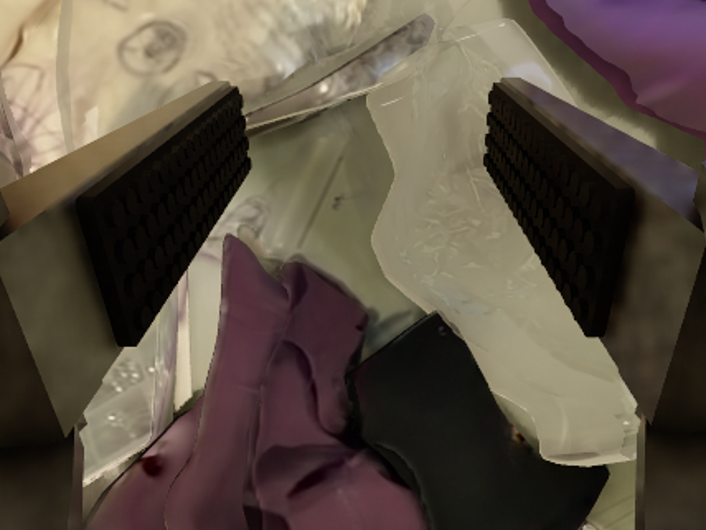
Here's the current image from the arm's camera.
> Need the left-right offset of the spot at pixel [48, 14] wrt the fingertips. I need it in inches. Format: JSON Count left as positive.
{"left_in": 5.6}
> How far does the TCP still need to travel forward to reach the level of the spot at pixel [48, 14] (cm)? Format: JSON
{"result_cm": 13.6}
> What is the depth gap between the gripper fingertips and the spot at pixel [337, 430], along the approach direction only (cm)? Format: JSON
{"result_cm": 5.0}
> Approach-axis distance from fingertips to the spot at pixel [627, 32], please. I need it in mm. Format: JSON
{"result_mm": 85}
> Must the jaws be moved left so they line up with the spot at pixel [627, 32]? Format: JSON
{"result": false}
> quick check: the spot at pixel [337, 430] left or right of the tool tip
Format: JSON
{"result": "left"}
